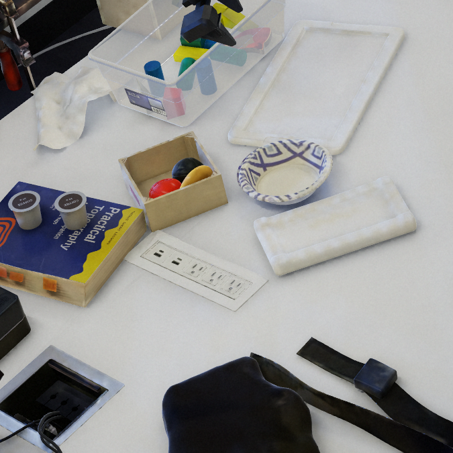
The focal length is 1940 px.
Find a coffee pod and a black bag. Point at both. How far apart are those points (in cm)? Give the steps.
Coffee pod: at (27, 207), depth ≈ 304.1 cm
Black bag: at (224, 403), depth ≈ 267.9 cm
Difference across the image ≈ 39.9 cm
Depth difference = 304.1 - 267.9 = 36.2 cm
Total distance = √(difference across the image² + depth difference²) = √(39.9² + 36.2²) = 53.9 cm
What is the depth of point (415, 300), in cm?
282.7
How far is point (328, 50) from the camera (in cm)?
332.9
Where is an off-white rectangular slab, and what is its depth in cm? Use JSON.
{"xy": [306, 81], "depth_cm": 327.6}
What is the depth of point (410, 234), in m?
2.938
